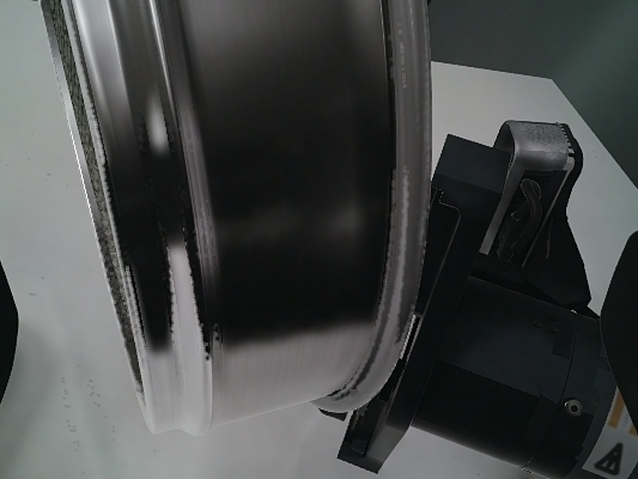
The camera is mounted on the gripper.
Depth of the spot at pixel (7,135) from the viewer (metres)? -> 0.448 metres
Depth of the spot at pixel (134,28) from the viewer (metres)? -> 0.095 metres
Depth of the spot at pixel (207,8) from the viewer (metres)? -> 0.097 metres
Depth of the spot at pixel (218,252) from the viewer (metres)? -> 0.110 metres
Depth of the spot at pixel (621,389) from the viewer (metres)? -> 0.113 metres
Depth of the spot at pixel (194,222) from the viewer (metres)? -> 0.105 metres
